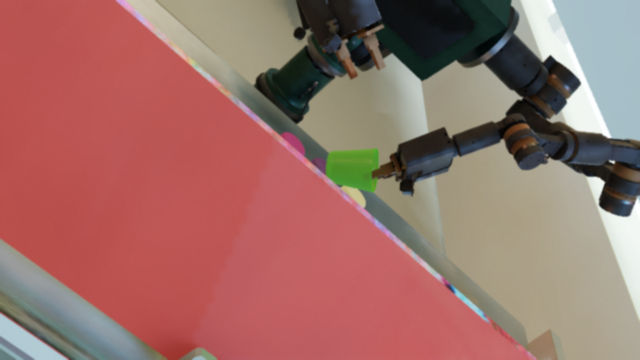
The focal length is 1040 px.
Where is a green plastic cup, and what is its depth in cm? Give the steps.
Position in the image: (346, 166)
Edge pixels: (352, 150), (352, 187)
Span in pixels = 187 - 150 = 37 px
True span: about 6.6 cm
Distance from the camera = focal length * true span / span in pixels = 1040 * 6.6 / 37 = 185.5 cm
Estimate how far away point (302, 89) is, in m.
2.38
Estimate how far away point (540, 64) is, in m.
2.30
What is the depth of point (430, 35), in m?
2.21
